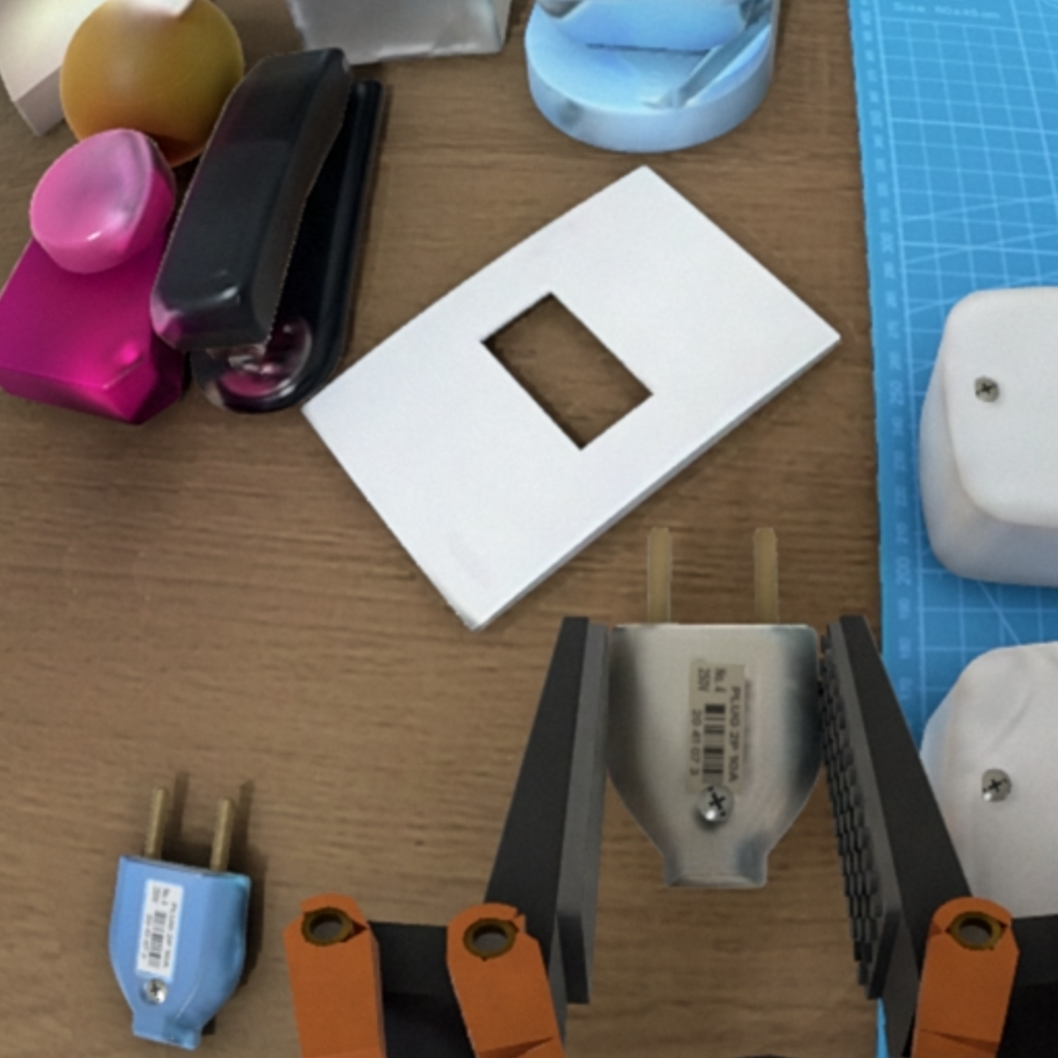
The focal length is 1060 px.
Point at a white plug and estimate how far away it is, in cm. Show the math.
Position in the image: (706, 733)
Opposite edges: (608, 706), (818, 709)
Apparent size = √((818 − 608)² + (709 − 706)²) = 210 px
Physical size ≈ 3.5 cm
Depth = focal length × physical size ÷ apparent size = 1060 × 3.5 ÷ 210 = 17.7 cm
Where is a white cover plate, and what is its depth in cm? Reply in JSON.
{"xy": [471, 510], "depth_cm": 26.7}
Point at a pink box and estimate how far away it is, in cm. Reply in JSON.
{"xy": [75, 252], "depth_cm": 27.2}
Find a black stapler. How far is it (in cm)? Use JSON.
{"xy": [275, 234], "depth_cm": 26.3}
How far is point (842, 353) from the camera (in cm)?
28.9
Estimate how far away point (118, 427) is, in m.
0.288
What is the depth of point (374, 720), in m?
0.251
